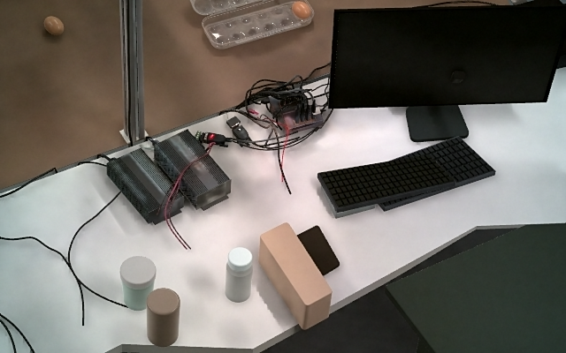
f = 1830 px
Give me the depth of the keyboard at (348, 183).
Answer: 4.45 m
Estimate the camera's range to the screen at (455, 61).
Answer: 4.39 m
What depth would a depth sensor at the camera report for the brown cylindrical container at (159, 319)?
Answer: 4.05 m
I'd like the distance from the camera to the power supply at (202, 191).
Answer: 4.38 m
